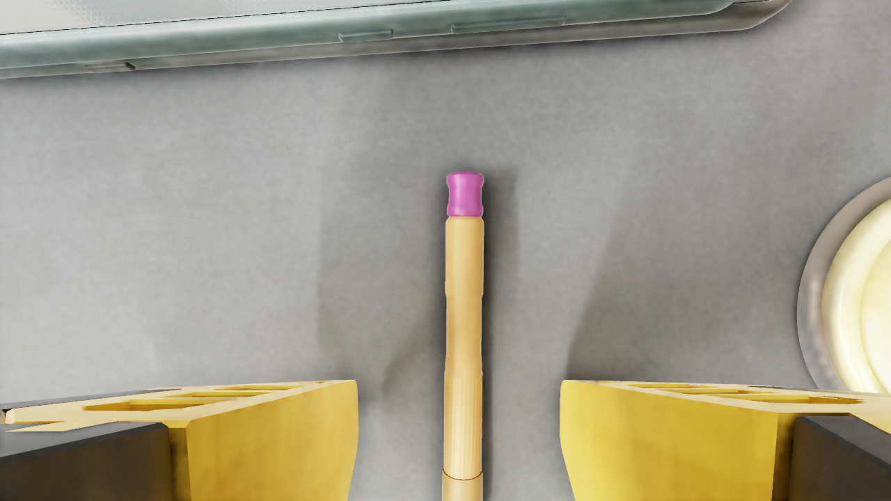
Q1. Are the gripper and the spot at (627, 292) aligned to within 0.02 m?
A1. No.

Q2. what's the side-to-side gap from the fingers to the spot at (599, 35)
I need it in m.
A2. Right by 0.029 m.

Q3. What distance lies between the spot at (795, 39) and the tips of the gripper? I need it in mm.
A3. About 107 mm.

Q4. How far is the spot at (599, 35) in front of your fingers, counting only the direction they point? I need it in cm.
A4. About 0.8 cm.

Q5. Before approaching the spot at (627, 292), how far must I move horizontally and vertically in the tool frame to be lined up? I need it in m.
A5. Right by 0.038 m, up by 0.022 m.

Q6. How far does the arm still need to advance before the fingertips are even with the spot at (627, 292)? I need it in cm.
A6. About 0.7 cm.

